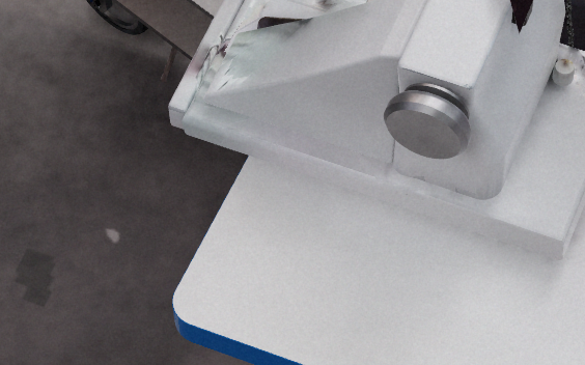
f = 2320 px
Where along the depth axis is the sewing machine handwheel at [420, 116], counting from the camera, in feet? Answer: 7.2 feet
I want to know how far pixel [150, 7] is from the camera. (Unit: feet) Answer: 10.4 feet
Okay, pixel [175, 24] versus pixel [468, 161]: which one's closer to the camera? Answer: Pixel [468, 161]
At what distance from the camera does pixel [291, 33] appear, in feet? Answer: 7.8 feet
